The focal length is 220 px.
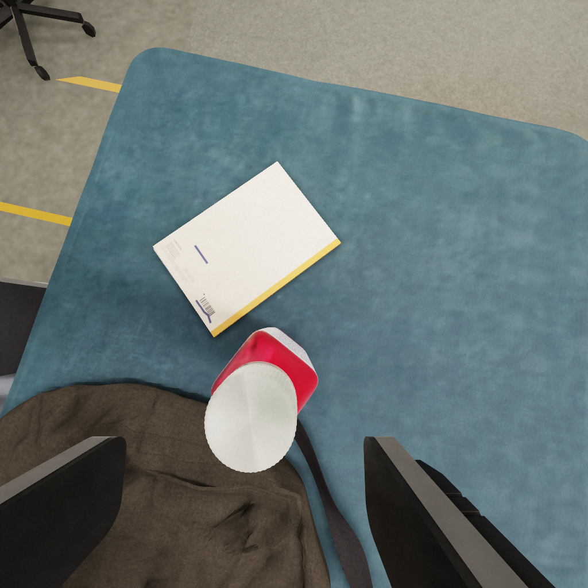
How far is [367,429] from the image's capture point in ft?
0.87

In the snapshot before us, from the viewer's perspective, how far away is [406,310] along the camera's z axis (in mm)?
283

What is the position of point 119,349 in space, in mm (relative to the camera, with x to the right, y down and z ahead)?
(-222, 70, 276)

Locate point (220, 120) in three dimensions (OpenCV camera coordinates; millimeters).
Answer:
(-107, -254, 319)

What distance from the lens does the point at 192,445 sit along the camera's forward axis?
0.23 m

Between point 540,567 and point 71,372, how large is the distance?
0.60 m

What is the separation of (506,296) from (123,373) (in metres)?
0.50

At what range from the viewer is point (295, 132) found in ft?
1.04

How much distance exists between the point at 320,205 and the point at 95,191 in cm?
31.5

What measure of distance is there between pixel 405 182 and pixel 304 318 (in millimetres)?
240

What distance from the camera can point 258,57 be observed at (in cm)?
124.6

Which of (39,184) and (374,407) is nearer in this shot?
(374,407)

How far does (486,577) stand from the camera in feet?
0.08

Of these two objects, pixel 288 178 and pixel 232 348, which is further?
pixel 288 178

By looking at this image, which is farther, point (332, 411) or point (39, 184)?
point (39, 184)

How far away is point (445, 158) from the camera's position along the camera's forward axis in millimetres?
312

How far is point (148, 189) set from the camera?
0.30m
